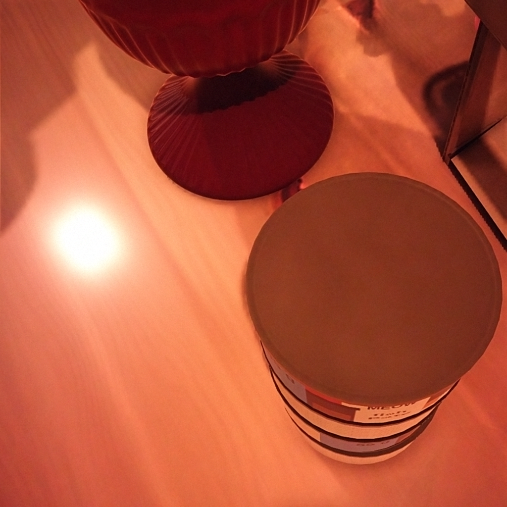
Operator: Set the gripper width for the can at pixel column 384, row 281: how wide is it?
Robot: 7.0 centimetres
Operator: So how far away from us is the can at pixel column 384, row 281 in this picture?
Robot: 16.1 centimetres
